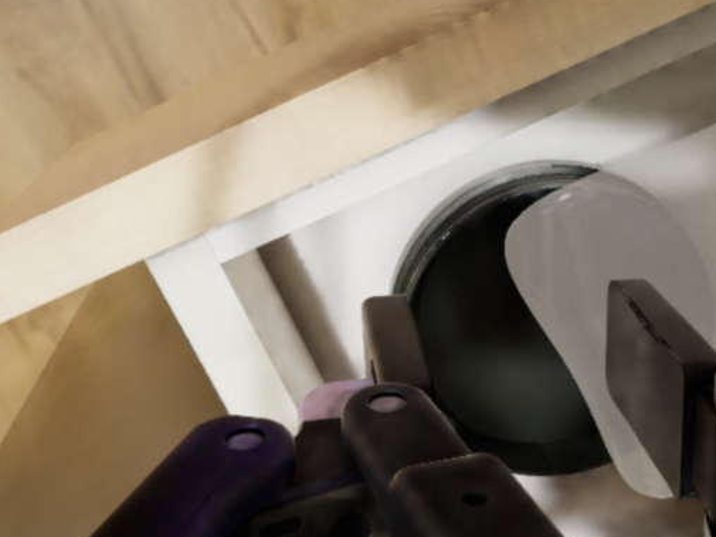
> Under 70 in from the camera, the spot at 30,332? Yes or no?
yes
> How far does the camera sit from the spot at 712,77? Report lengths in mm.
around 291 mm
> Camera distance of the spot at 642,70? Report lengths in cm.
around 23.6 cm
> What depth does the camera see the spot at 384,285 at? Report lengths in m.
around 0.308 m
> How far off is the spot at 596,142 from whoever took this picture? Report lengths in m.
around 0.296 m
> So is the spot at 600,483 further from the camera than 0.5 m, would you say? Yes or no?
no
